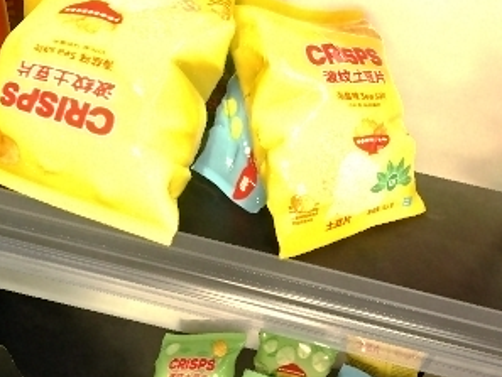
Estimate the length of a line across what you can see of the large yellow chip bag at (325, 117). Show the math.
Real span: about 22.4 cm
Endpoints: (296, 7), (356, 232)
Apparent span = sqrt((356 - 296)^2 + (232 - 7)^2) = 233 px
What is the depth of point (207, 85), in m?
0.313
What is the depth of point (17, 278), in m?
0.742
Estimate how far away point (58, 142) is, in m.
0.274
